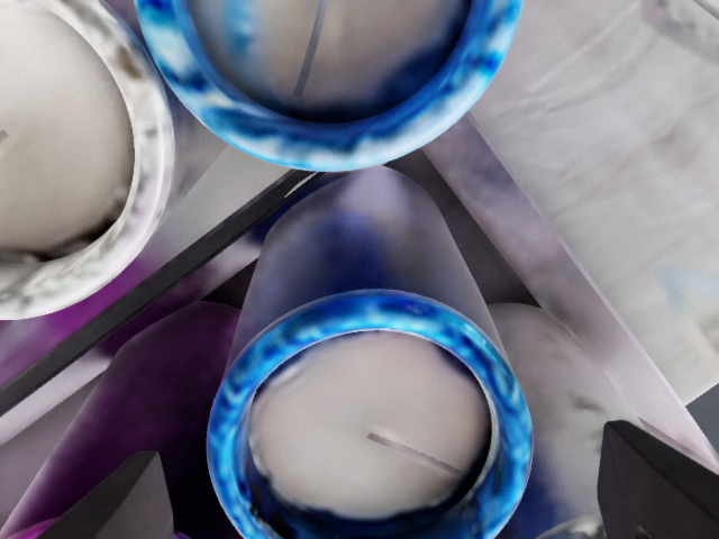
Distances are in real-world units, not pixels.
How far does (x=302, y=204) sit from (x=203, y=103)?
0.080m

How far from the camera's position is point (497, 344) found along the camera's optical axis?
0.129 metres

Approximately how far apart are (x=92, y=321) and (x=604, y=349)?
0.436ft

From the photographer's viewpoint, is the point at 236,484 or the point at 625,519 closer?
the point at 625,519

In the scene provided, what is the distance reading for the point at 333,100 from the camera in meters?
0.117

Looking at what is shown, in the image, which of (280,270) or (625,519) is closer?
(625,519)

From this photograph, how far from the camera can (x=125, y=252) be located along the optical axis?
4.50 inches

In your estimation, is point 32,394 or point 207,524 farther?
point 32,394

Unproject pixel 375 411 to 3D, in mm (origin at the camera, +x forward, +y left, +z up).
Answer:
(131, -3, -23)

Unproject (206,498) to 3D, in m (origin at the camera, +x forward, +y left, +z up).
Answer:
(0.147, 0.028, -0.042)

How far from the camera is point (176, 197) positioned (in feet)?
0.425

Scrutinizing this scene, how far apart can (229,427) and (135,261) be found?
0.297ft

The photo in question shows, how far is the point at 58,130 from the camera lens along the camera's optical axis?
120 millimetres

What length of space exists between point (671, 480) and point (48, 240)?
0.094m

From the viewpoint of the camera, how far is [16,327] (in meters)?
0.217

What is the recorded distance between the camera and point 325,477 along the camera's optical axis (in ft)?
0.443

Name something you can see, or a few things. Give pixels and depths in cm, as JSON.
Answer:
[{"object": "blue candle", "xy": [415, 352], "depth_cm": 12.7}]

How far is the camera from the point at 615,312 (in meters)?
0.197
